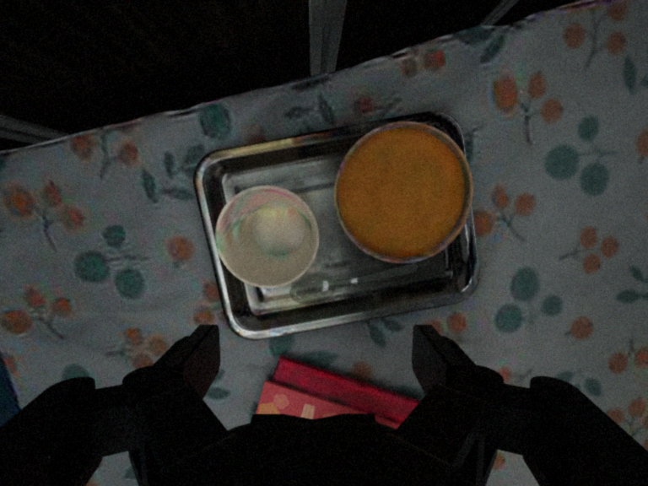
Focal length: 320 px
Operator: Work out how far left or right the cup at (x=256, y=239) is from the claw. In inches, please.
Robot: My estimate is 2.4 inches to the left.
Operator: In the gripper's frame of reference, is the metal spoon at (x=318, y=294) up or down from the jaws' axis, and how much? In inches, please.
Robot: The up/down offset of the metal spoon at (x=318, y=294) from the tool axis, in the end effector's frame, is 1.3 inches down.
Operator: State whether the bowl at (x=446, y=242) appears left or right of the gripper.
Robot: Confirmed: right.
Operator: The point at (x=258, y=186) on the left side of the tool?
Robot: Yep
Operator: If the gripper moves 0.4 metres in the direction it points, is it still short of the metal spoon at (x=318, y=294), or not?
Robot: Nope
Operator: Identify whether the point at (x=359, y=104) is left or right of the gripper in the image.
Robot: Right, judging by the image.
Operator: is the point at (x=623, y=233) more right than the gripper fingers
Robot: Yep
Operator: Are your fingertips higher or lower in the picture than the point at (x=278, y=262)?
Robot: In the picture, the fingertips appear lower than the point at (x=278, y=262).
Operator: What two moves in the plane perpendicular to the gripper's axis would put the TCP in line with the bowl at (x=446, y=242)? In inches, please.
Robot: It's 4.3 inches to the right and 1.0 inches up.
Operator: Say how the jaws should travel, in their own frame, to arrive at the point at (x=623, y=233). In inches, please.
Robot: The hand-frame displacement from the fingertips to the point at (x=623, y=233) is 12.5 inches to the right, 1.1 inches up and 7.5 inches forward.
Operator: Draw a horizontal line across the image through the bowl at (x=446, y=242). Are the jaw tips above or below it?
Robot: The jaw tips appear below the bowl at (x=446, y=242) in the image.
